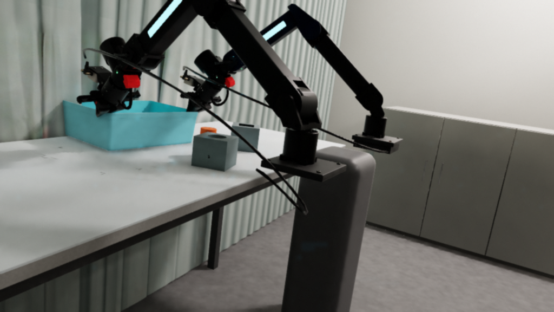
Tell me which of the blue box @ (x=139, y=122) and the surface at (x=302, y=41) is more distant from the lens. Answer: The surface at (x=302, y=41) is more distant.
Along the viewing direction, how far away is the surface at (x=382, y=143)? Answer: Looks like 1.12 m.
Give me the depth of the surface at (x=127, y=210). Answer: Looks like 0.71 m.
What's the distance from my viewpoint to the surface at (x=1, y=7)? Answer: Approximately 0.99 m.
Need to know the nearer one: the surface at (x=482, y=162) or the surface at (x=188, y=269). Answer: It's the surface at (x=188, y=269).
